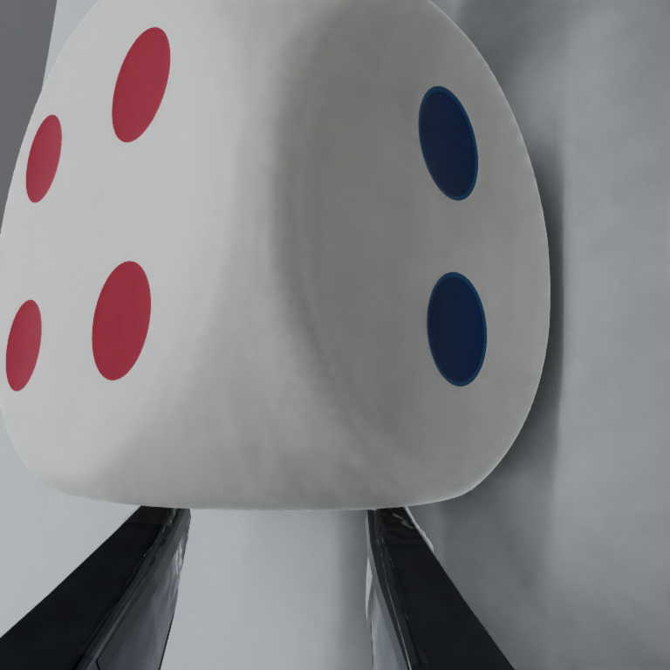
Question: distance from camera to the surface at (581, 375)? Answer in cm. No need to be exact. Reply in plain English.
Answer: The surface at (581, 375) has a depth from the camera of 11 centimeters.

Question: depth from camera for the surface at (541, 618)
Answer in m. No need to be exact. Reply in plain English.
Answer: In this image, the depth of the surface at (541, 618) is roughly 0.11 meters.

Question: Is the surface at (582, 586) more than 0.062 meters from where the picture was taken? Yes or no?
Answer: Yes.

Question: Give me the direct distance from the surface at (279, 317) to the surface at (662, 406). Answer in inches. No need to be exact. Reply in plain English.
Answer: distance from the surface at (279, 317) to the surface at (662, 406) is roughly 3 inches

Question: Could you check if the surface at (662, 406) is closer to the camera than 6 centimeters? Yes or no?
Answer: No.

